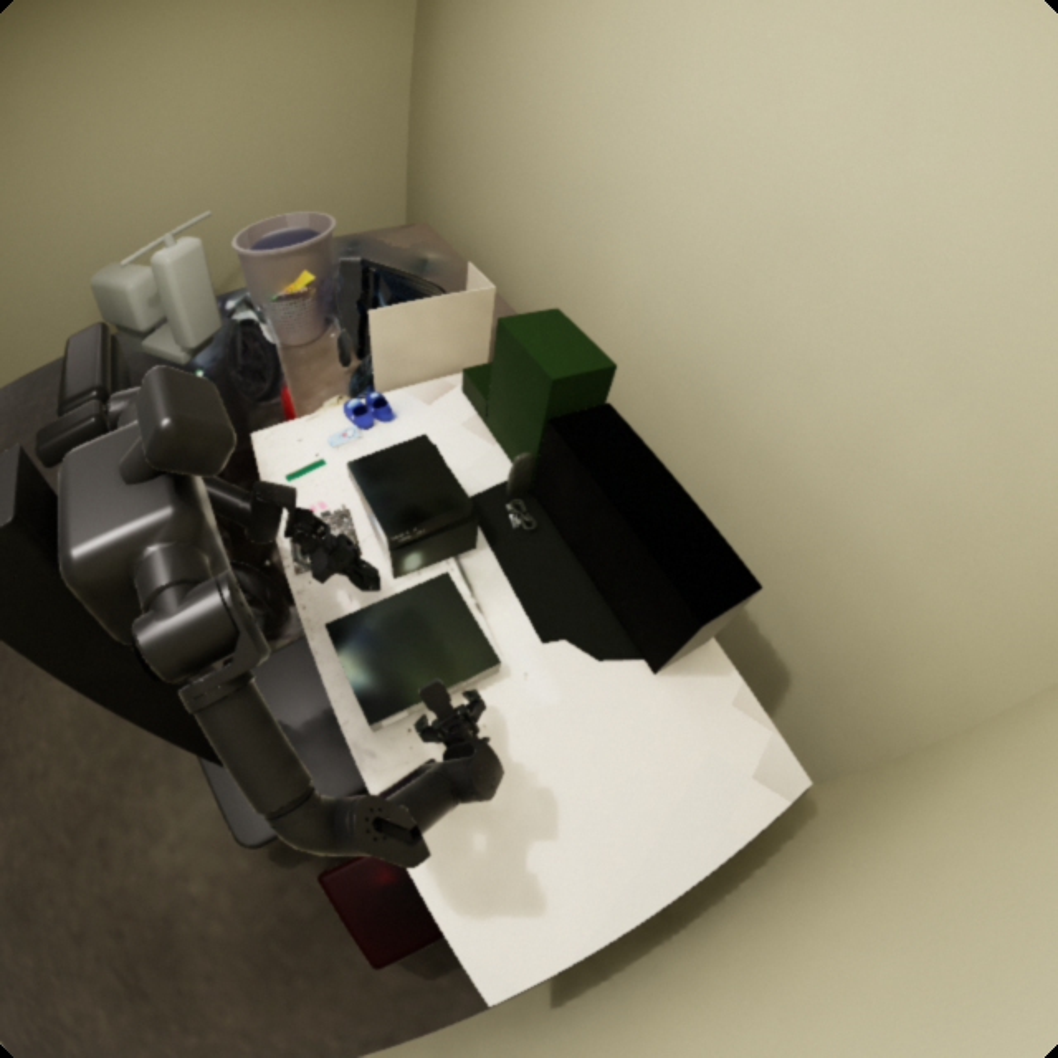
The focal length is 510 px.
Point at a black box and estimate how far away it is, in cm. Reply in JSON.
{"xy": [670, 582], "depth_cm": 104.3}
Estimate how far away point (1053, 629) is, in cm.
78.1
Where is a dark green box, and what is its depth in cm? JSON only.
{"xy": [556, 382], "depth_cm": 119.8}
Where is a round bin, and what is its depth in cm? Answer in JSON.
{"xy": [275, 290], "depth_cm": 167.8}
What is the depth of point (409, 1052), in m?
0.97
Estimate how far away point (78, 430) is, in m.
1.28
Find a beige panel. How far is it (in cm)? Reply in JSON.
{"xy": [419, 333], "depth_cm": 159.9}
